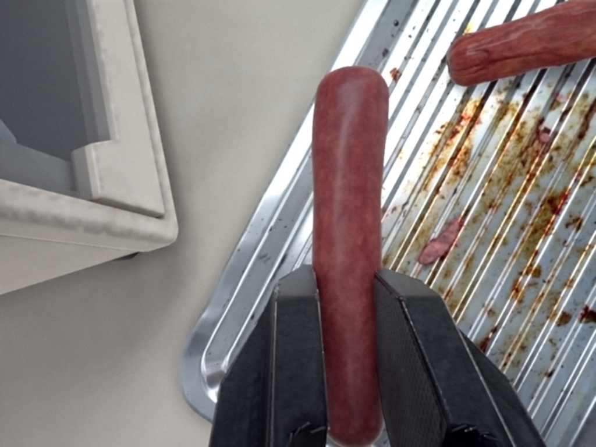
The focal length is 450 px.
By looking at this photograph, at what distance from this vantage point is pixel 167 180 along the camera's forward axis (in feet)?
0.519

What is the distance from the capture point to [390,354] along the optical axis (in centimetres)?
8.1

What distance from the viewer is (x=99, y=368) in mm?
179

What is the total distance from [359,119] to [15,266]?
0.109m

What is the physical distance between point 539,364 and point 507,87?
0.296 feet

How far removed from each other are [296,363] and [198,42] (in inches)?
6.41

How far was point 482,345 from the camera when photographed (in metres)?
0.142

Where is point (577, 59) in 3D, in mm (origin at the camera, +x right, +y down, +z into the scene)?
(86, -50, 136)

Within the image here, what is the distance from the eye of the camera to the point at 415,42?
0.522 ft

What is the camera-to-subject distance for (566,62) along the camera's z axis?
137mm

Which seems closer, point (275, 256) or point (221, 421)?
point (221, 421)

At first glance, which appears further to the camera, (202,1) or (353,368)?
(202,1)

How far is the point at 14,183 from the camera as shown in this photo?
3.67 inches

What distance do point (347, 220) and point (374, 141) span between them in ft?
0.061

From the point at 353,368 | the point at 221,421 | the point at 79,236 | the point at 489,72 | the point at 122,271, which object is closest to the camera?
the point at 221,421

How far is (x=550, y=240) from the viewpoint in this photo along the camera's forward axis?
0.462 feet

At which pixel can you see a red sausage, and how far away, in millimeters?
(469,56), 139 millimeters

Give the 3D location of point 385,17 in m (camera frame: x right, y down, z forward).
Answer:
(0.031, -0.072, 0.157)
